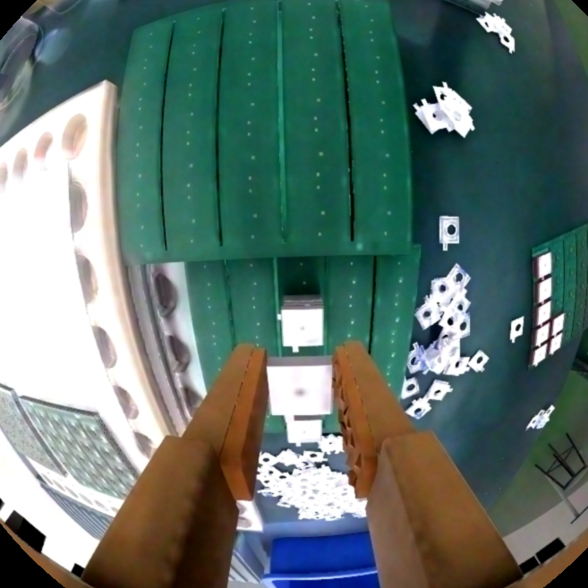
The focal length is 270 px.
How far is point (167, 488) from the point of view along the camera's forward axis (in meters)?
0.022

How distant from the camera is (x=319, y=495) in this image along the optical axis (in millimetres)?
196

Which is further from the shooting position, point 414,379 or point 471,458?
point 471,458

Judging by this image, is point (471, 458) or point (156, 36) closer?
point (156, 36)

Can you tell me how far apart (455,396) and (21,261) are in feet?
1.061

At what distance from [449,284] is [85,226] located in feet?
0.679

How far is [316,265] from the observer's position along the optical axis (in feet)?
0.396

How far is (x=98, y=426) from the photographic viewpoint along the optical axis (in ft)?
0.421

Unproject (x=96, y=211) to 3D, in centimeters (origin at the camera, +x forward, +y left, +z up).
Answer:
(10.1, 9.6, 3.8)

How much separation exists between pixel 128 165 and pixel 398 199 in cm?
10.4

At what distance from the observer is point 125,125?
79 millimetres

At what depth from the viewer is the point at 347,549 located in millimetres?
222

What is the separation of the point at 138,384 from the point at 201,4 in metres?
0.247

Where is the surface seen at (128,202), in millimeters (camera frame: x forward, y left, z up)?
(88, 66, 35)

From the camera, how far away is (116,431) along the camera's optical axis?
13.9 centimetres

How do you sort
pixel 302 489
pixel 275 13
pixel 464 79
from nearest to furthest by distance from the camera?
pixel 275 13 < pixel 464 79 < pixel 302 489

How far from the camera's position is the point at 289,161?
8.2 cm
